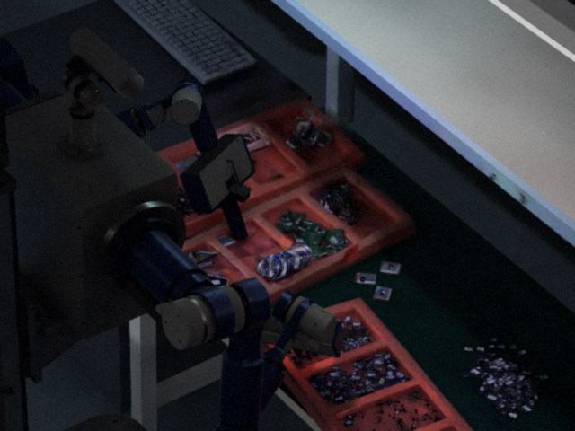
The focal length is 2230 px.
**Judge whether the keyboard at 179,22 lies more than 2 m away from the camera. Reply YES or NO.**
YES

**Compared with the spot at pixel 169,426, is the spot at pixel 84,295 farther from the camera? Reply YES or NO.**
NO

**Is the spot at pixel 144,359 nearer than 2 m to the camera or not? Reply YES or NO.**
NO

**What's the distance from my viewpoint to the spot at pixel 56,183 (meters)? Answer in a sentence.**
It's 3.49 m away.

**What is the depth value of the spot at pixel 286,417 (meters)? Tell me briefly.**
Maybe 4.89 m.

**What's the depth of the spot at pixel 314,278 in this frame (meters)? Answer in a sentence.**
The camera is 4.16 m from the spot at pixel 314,278.

**Depth estimate for the spot at pixel 315,353, please. (in meters) Tell me briefly.**
About 3.89 m.

**What's the distance between the keyboard at 179,22 and the spot at pixel 56,183 (meters)? Tell me briefly.**
~1.39 m

